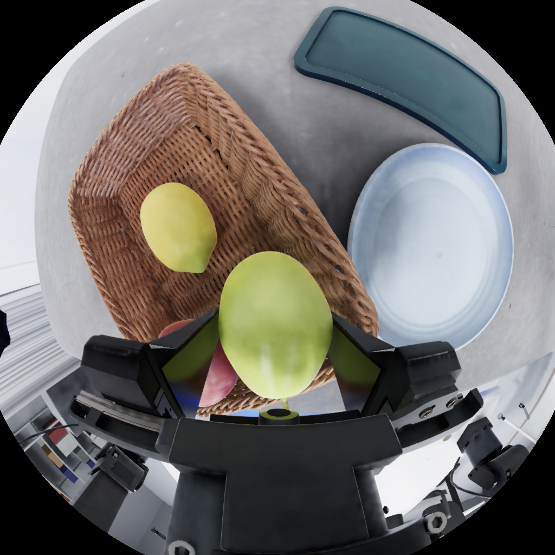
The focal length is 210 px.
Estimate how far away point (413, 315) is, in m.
0.175
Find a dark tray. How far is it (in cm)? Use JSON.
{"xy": [356, 52], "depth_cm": 12.1}
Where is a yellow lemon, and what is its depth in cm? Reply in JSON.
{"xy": [188, 229], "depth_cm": 12.7}
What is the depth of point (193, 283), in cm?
18.7
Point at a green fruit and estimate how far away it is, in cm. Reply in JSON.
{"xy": [255, 318], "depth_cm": 9.2}
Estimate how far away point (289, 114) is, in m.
0.156
